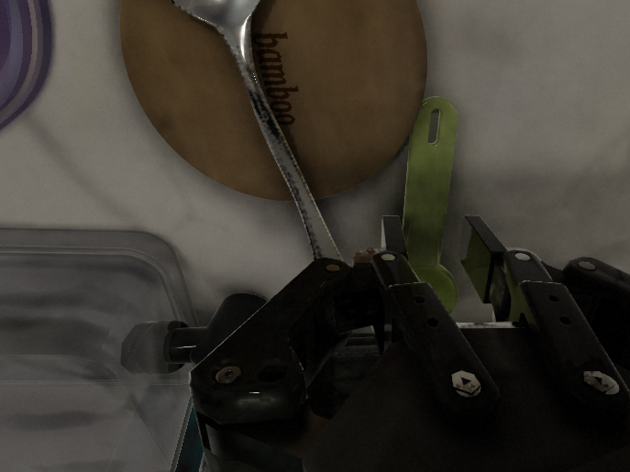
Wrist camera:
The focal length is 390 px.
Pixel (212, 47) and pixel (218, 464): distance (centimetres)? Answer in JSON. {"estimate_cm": 11.7}
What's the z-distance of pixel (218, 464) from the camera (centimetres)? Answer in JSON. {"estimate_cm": 8.8}
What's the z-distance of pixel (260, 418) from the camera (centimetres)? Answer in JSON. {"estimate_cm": 8.0}
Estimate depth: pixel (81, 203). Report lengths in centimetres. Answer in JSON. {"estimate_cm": 18.4}
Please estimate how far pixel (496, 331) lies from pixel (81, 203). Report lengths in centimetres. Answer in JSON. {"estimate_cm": 17.6}
